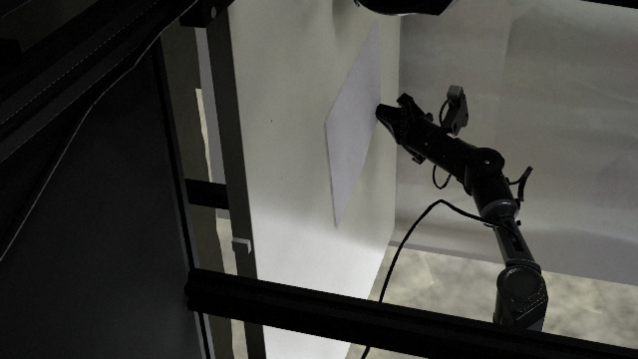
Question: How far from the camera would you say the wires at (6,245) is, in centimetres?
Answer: about 46.4cm

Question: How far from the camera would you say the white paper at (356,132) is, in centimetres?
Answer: about 120.6cm

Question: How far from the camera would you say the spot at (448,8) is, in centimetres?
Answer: about 57.0cm

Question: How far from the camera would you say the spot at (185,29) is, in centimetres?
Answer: about 223.2cm

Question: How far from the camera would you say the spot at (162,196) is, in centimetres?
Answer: about 66.7cm

